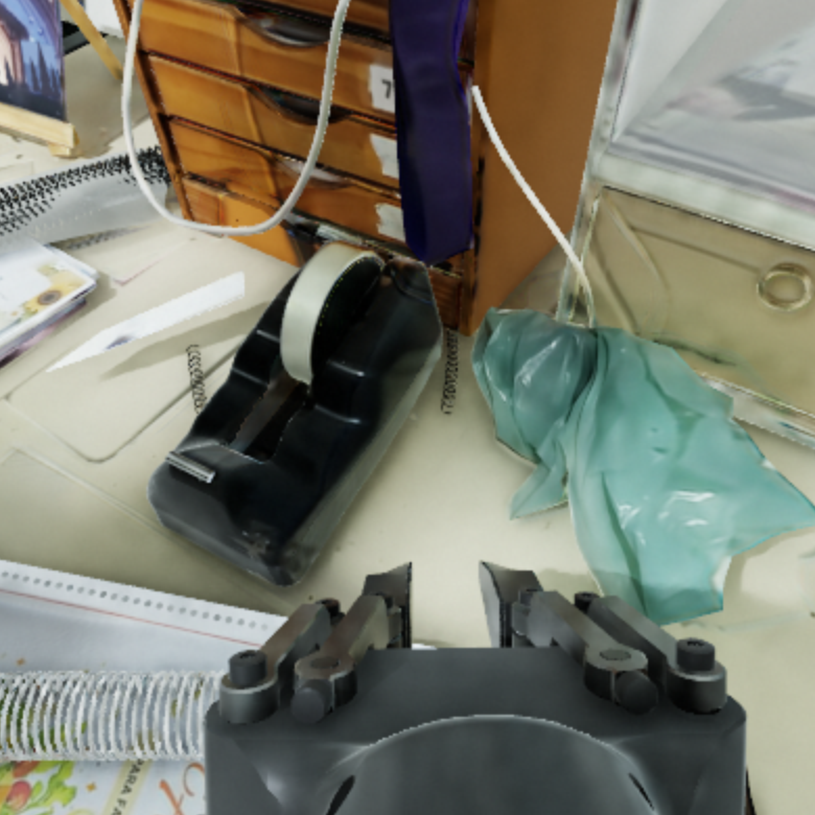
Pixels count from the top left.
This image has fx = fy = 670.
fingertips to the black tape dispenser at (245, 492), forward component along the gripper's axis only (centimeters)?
around 8.7 cm

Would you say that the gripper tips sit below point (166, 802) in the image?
no

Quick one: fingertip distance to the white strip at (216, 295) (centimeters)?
around 28.1 cm

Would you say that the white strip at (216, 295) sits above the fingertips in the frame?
yes

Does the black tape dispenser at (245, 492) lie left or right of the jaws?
left

